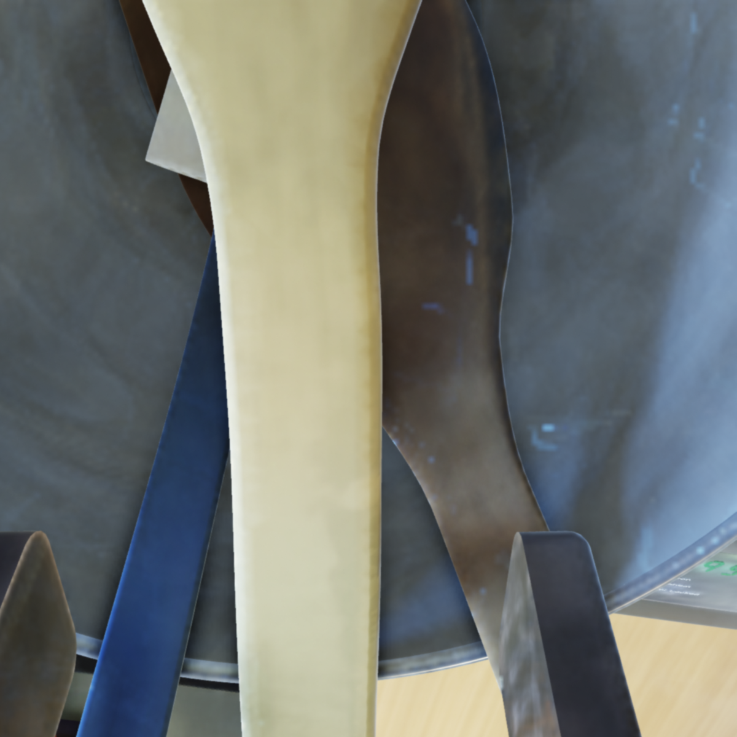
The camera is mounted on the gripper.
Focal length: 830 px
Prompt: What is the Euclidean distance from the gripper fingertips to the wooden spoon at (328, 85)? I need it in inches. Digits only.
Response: 2.3

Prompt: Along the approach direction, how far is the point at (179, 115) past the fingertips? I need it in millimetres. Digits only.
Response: 105

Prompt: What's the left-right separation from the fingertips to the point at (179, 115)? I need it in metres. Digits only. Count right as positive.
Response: -0.026

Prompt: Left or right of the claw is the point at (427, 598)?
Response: right

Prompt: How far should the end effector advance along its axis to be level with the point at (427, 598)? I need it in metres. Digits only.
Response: 0.048

